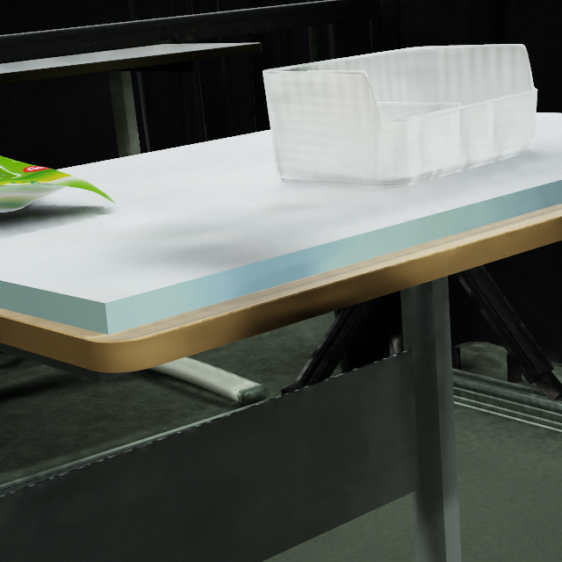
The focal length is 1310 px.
So how far away from us is the spot at (399, 13) in this picture? Give it in m. Just the number.
Answer:
2.45
Is the spot at (500, 484) located more distant from the camera compared to the green plastic food bag seen at (19, 189)? (yes/no)
Answer:
Yes.
please estimate depth for the spot at (332, 29)
Give it in m. Just the number.
Answer:
2.54
Estimate the real-world distance between the green plastic food bag seen at (19, 189) and the spot at (77, 205). Give it in m. Just the number.
Answer:
0.08
delta depth the spot at (559, 538) vs the spot at (77, 205)? Give it in m. Just the number.
Answer:
0.82
For this photo, is the clear plastic divided box seen at (340, 151) or the spot at (449, 514) closer to the camera?
Answer:
clear plastic divided box seen at (340, 151)
